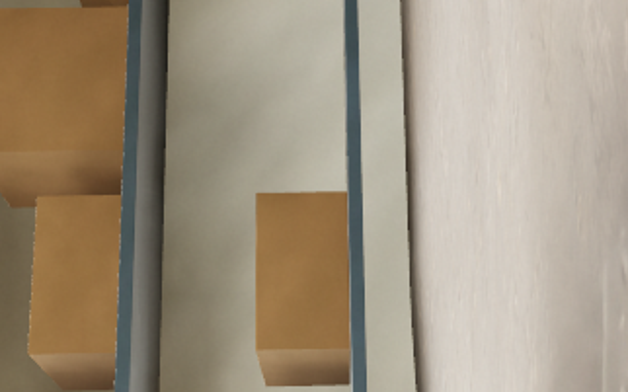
**Question:** Tell me the distance between pixel (x=492, y=274) and pixel (x=494, y=242). Report lengths in meters.
**Answer:** 0.05 metres.

**Question:** Can you measure pixel (x=474, y=203) to pixel (x=502, y=272)? Report lengths in meters.
**Answer:** 0.32 metres.

**Question:** Is the gap between the camera and pixel (x=504, y=334) smaller than 3 metres?
**Answer:** Yes.

**Question:** Is distance camera to pixel (x=494, y=242) smaller than 3.5 metres?
**Answer:** Yes.

**Question:** How far is pixel (x=504, y=379) from where the picture was taken? Report lengths in meters.
**Answer:** 1.69 metres.

**Question:** Which is the more faraway one, pixel (x=502, y=272) or pixel (x=474, y=203)?
**Answer:** Pixel (x=474, y=203).

**Question:** Determine the distance from pixel (x=504, y=379) to pixel (x=504, y=334). Report lengths in meters.
**Answer:** 0.06 metres.

**Question:** Find the depth of pixel (x=474, y=39). Report lengths in meters.
**Answer:** 1.92 metres.

